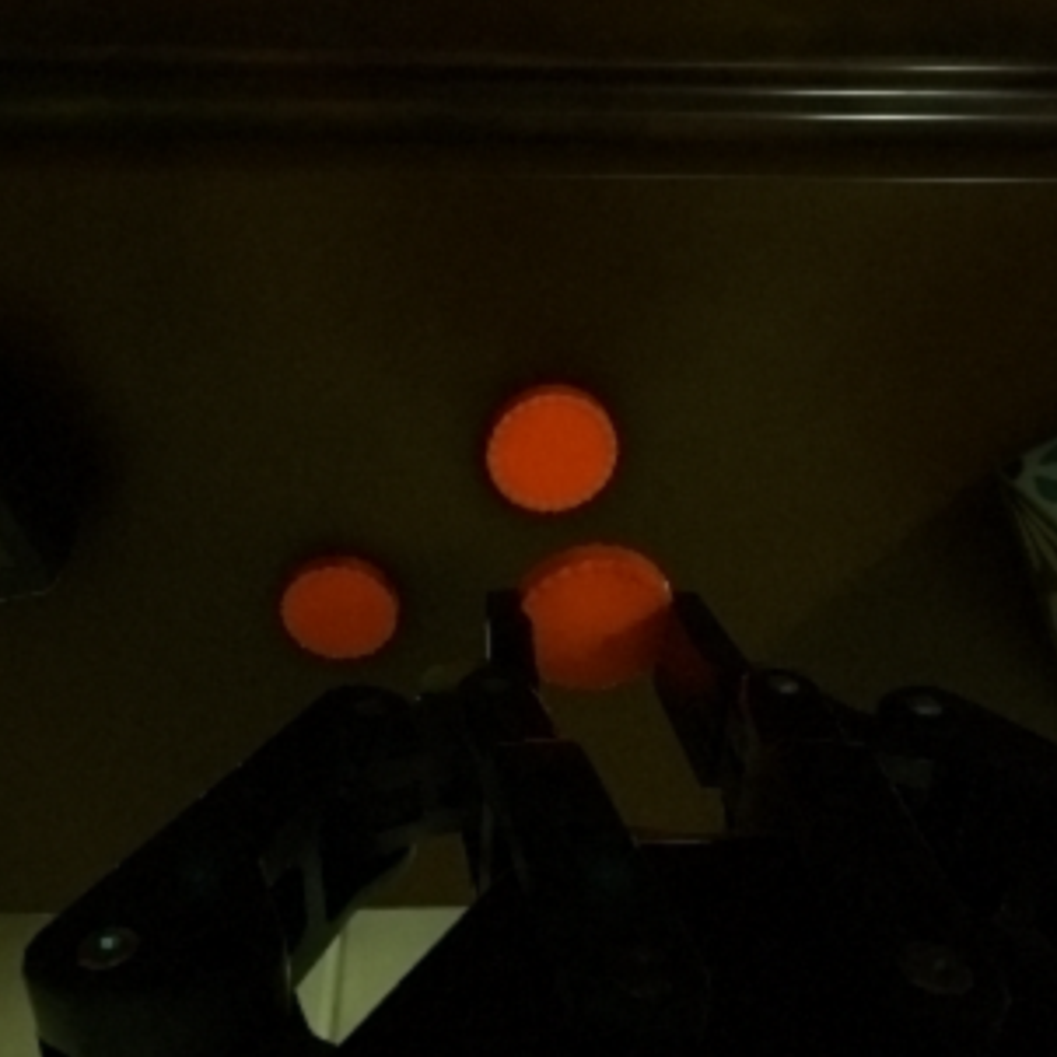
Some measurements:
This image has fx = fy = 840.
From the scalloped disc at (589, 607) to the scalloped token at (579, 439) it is 5.9 centimetres.
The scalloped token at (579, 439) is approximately 3.2 centimetres in width.
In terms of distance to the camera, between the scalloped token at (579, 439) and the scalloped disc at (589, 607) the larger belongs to the scalloped token.
